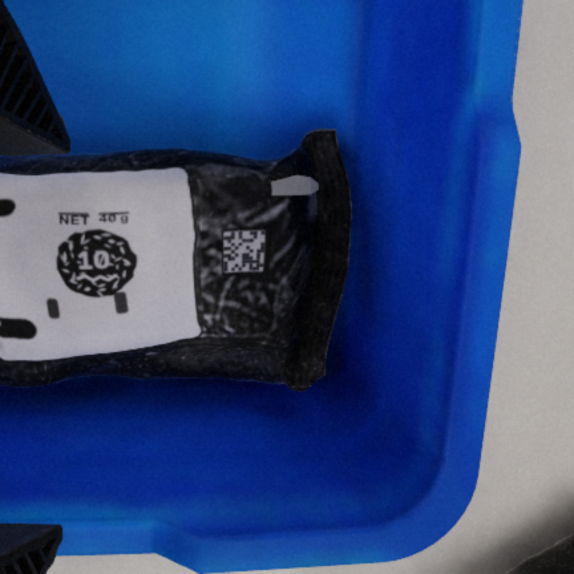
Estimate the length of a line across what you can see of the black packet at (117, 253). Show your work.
Real span ≈ 6.8 cm
Endpoints: (117, 150), (117, 376)
Span in the image = 376 - 150 = 226 px
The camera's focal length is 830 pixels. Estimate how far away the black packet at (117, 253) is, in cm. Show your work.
Depth = focal length * real span / span in the image = 830 * 6.8 / 226 = 25.0 cm
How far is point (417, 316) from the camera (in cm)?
23.6
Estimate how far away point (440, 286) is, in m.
0.223
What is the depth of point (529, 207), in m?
0.293
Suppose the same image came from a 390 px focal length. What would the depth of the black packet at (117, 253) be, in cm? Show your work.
Depth = focal length * real span / span in the image = 390 * 6.8 / 226 = 11.7 cm
